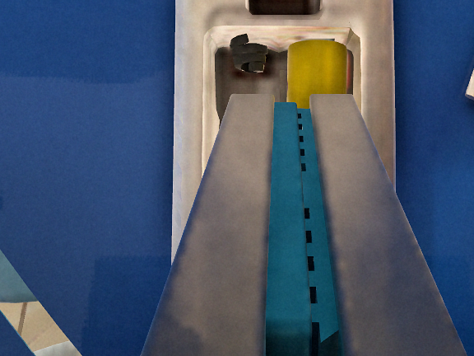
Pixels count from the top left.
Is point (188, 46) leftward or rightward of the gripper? left
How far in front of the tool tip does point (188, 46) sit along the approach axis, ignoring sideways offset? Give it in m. roughly 0.021 m
